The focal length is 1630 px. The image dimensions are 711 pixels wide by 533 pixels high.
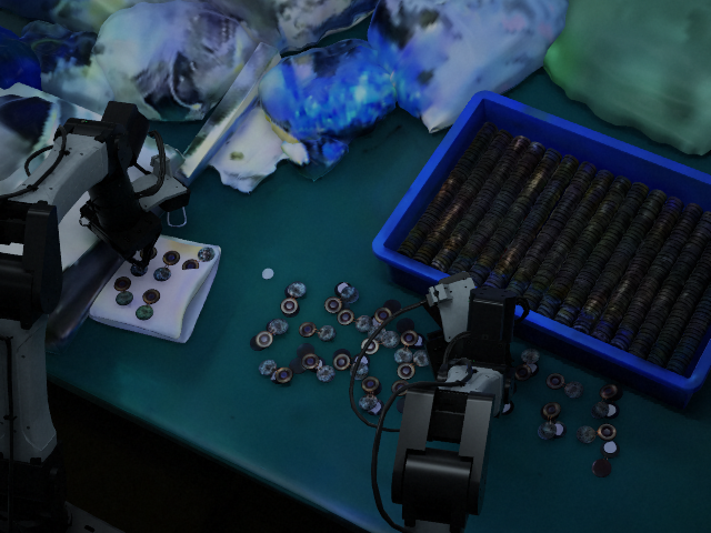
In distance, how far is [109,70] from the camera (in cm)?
239.7

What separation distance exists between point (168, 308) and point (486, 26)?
2.019 feet

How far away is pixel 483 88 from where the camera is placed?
7.690 feet

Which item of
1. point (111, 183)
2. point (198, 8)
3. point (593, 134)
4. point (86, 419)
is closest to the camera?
point (111, 183)

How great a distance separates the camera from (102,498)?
2.590 metres

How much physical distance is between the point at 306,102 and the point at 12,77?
0.438 m

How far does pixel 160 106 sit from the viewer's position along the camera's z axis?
238.2cm

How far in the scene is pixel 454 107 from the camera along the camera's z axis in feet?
7.659

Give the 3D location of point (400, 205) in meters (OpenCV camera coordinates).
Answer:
(0.061, -0.082, 2.191)

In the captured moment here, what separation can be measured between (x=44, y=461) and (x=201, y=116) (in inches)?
25.93

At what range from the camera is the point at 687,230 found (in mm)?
2158

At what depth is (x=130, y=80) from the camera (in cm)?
237.9

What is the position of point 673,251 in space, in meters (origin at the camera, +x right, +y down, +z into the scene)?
(0.420, -0.020, 2.143)

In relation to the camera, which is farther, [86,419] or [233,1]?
[86,419]

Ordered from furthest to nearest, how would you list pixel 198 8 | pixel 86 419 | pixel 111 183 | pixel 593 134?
1. pixel 86 419
2. pixel 198 8
3. pixel 593 134
4. pixel 111 183

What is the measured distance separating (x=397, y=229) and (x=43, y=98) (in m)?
0.576

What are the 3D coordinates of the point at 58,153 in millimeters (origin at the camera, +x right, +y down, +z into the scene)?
(-358, -136, 1958)

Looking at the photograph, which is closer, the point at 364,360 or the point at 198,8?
the point at 364,360

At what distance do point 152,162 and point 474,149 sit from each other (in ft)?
1.462

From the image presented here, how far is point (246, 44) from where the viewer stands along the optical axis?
2427mm

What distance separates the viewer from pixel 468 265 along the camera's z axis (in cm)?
216.6

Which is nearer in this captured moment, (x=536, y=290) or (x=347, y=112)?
(x=536, y=290)

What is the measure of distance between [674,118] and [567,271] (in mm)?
309
